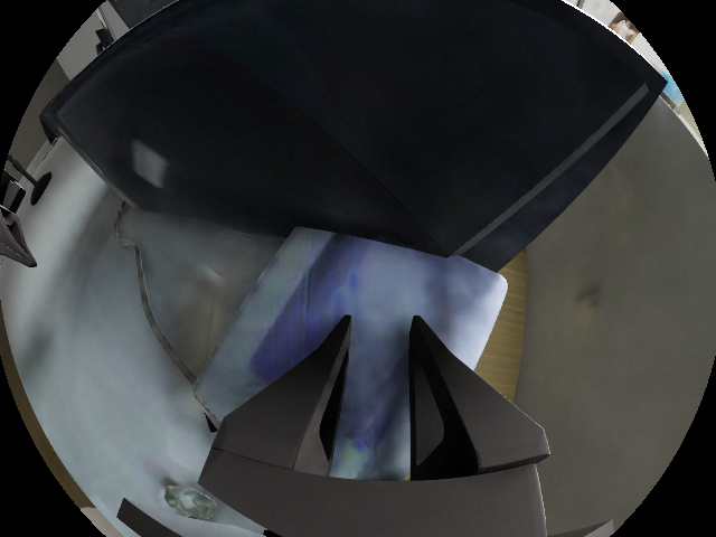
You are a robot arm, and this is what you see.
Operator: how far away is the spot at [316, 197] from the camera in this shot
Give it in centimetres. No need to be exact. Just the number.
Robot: 11
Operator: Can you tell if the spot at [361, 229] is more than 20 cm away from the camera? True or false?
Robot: false
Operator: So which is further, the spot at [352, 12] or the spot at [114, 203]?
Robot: spot at [114, 203]
